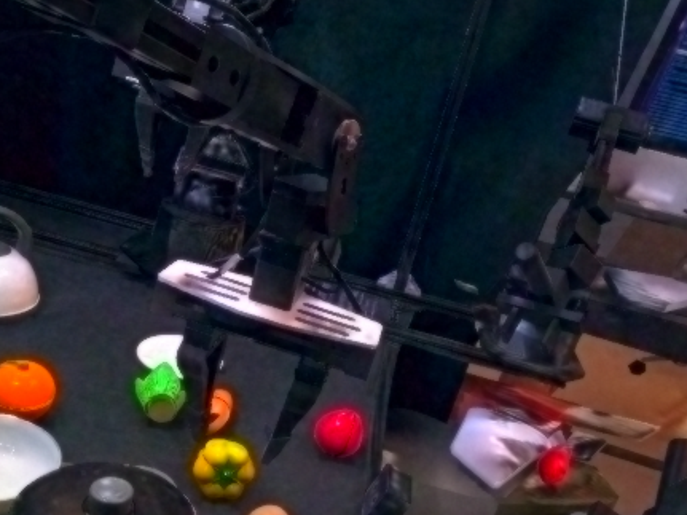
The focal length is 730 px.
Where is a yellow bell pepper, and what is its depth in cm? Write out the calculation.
Position in the image: (223, 459)
Endpoints: (208, 441), (253, 474)
Size in the image = sqrt((253 - 208)^2 + (474 - 441)^2) = 56 px
True size ≈ 5.1 cm
Distance = focal length * true size / size in the image = 730 * 5.1 / 56 = 66.5 cm
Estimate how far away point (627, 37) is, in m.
1.120
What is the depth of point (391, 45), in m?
1.090
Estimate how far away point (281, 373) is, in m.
0.897
